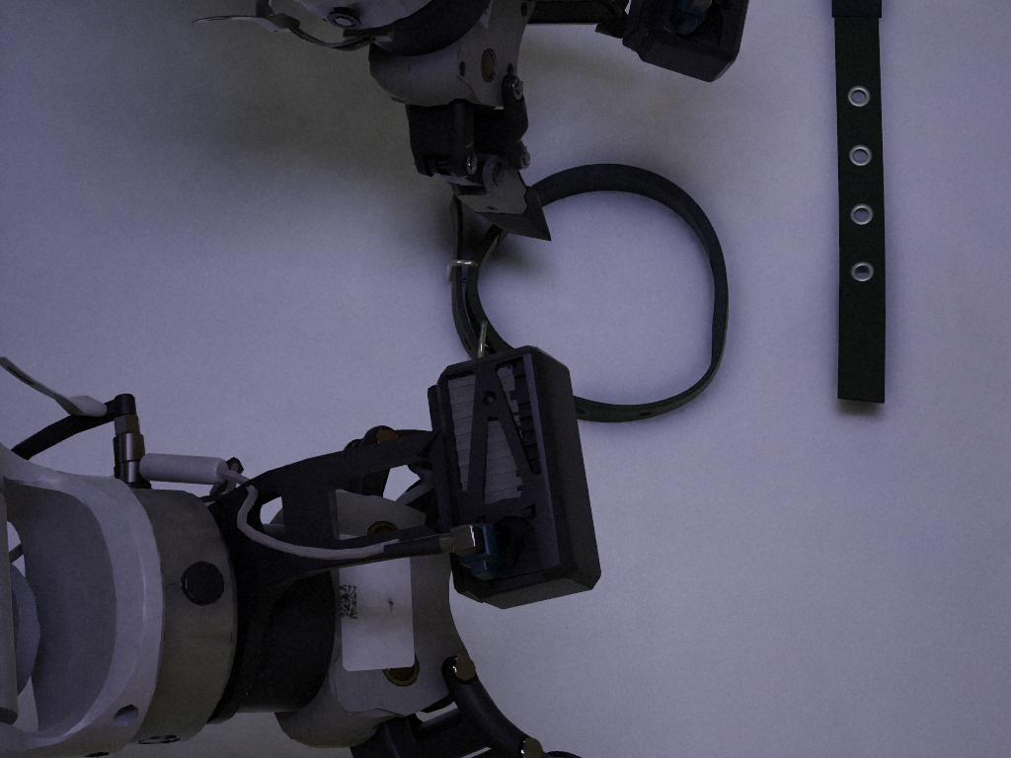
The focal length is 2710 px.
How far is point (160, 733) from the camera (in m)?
0.783
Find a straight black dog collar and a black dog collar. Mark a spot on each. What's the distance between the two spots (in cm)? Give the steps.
Straight black dog collar: at (861, 136), depth ~ 115.5 cm
Black dog collar: at (621, 172), depth ~ 113.5 cm
Offset across the image ~ 10.4 cm
Depth offset = 115.5 - 113.5 = 2.0 cm
Straight-line distance = sqrt(offset across the image**2 + depth offset**2) = sqrt(10.4**2 + 2.0**2) = 10.6 cm
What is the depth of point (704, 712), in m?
1.084
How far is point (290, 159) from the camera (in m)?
1.171
